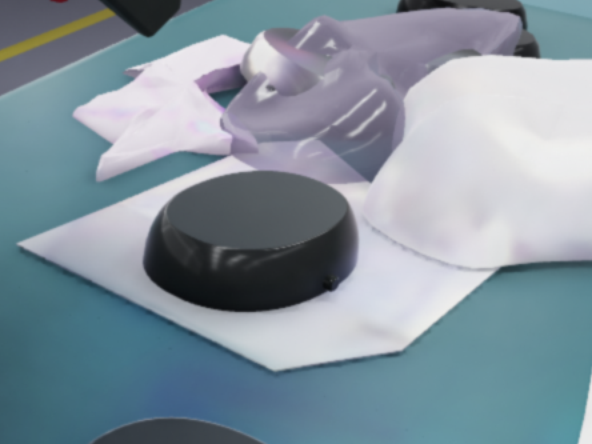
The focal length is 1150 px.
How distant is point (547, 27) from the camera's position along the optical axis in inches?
34.36

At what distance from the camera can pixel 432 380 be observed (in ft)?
1.344

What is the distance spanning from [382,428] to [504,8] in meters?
0.498

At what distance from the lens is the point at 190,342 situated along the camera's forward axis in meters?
0.414

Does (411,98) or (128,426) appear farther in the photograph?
(411,98)

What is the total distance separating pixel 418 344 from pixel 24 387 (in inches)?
5.73

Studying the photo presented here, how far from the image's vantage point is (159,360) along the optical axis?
40.1 centimetres

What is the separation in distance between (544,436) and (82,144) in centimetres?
28.1

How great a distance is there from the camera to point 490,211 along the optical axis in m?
0.491

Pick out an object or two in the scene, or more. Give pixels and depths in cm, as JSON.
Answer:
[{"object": "white rag", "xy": [158, 123], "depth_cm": 57.1}, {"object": "black oval shell", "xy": [294, 262], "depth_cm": 43.4}, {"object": "white sheet", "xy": [291, 336], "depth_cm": 42.1}]

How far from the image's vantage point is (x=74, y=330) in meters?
0.412

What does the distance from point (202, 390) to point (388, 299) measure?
0.100 metres

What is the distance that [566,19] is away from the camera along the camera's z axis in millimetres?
902

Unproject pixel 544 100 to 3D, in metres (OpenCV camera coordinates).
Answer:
(0.122, -0.060, 0.565)

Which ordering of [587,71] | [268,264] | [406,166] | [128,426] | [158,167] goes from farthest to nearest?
[587,71] → [158,167] → [406,166] → [268,264] → [128,426]

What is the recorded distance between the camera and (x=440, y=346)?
17.01 inches

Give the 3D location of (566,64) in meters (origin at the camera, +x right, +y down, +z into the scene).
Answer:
(0.150, -0.087, 0.638)

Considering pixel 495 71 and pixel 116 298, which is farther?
pixel 495 71
